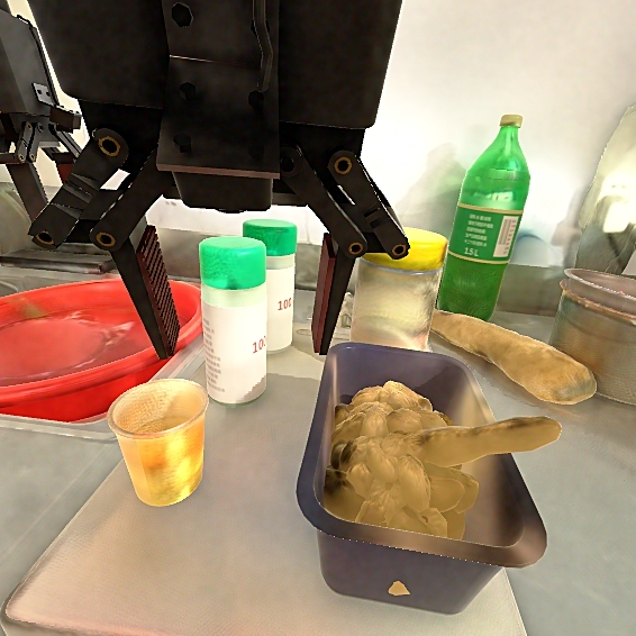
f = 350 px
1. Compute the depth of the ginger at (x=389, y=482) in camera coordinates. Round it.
Looks like 20 centimetres.
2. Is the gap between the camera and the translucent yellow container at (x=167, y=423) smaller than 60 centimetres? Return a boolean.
True
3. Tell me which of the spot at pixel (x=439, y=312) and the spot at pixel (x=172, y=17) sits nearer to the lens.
The spot at pixel (x=172, y=17) is nearer the lens.
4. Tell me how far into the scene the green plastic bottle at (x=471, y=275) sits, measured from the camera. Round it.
57 centimetres, roughly.
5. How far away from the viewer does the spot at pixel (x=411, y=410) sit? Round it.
The camera is 24 centimetres from the spot at pixel (x=411, y=410).
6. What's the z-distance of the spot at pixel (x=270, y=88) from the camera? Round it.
Roughly 9 centimetres from the viewpoint.
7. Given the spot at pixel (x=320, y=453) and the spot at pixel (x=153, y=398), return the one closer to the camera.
The spot at pixel (x=320, y=453) is in front.
